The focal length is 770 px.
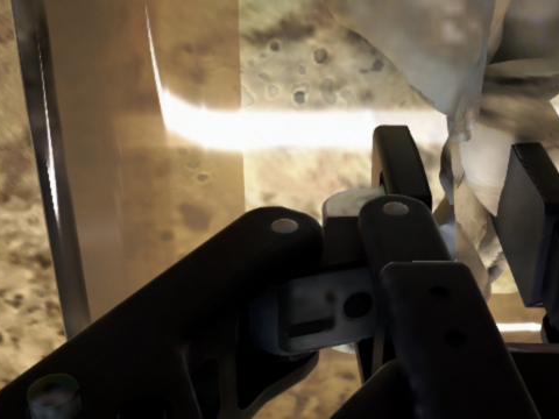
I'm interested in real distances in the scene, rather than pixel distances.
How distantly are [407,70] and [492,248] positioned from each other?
46mm

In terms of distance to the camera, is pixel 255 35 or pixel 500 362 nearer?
pixel 500 362

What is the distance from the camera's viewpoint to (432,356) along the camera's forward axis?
0.09 meters

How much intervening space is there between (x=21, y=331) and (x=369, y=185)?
126 millimetres

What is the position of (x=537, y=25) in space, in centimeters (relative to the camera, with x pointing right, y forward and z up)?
(5.4, 16.1, 3.9)

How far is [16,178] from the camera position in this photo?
0.23 metres

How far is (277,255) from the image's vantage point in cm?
11.3

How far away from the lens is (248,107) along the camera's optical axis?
22.1cm

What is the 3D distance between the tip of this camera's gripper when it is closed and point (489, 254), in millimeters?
24

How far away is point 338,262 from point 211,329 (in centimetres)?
2.7

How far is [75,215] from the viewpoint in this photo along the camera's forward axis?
0.17 m

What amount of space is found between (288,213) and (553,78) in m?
0.07

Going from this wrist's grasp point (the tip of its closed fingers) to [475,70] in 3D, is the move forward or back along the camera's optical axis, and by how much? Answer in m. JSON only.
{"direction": "back", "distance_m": 0.022}

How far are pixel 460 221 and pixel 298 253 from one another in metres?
0.06

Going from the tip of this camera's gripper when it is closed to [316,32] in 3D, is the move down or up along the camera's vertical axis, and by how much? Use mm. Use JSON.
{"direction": "up", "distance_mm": 39}

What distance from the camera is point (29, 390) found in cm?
8.3

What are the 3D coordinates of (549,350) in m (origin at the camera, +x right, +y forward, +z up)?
(0.036, 0.101, -0.019)

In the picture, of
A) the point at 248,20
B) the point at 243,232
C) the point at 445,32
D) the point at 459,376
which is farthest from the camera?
the point at 248,20

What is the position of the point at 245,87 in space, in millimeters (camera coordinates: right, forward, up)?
(-10, 218, 34)

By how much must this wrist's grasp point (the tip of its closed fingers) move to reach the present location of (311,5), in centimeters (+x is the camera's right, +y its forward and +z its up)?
(-2.9, 3.8, 4.5)

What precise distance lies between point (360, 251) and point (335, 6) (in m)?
0.06

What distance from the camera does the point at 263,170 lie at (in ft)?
0.76

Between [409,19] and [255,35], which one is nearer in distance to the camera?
[409,19]

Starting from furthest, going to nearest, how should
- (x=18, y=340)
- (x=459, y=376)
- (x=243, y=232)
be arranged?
(x=18, y=340) > (x=243, y=232) > (x=459, y=376)

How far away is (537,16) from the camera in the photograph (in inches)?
6.34

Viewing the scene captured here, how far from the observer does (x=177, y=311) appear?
100mm

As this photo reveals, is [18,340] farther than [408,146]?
Yes
